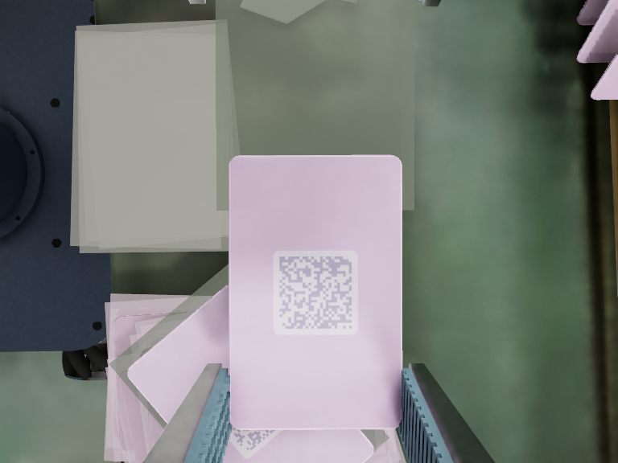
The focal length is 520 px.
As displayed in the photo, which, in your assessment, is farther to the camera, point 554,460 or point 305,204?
point 554,460

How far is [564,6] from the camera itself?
223 mm

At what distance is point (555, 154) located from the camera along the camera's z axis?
0.732ft

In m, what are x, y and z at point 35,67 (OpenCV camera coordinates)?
(-0.366, -0.219, 0.689)

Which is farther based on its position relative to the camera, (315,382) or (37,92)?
(37,92)

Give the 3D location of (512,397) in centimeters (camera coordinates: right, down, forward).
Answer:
(8.8, 7.2, 22.2)

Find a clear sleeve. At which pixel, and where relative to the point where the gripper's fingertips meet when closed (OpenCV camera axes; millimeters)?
(159, 329), offset (-59, -16, 31)

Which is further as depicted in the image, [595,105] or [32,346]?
[32,346]

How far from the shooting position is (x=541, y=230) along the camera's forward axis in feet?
0.731

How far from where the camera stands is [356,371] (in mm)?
160

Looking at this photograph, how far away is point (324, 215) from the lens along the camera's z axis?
160 millimetres

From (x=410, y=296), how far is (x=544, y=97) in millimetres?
104

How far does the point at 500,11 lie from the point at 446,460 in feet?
0.622

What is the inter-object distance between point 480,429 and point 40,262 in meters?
0.638

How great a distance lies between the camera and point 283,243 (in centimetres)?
16.0

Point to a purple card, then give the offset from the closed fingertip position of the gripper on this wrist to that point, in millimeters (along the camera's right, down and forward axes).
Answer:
(303, 369), offset (-4, -10, -5)

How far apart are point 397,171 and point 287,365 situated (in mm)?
69

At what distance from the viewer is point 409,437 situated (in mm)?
146

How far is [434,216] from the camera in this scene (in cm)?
22.2
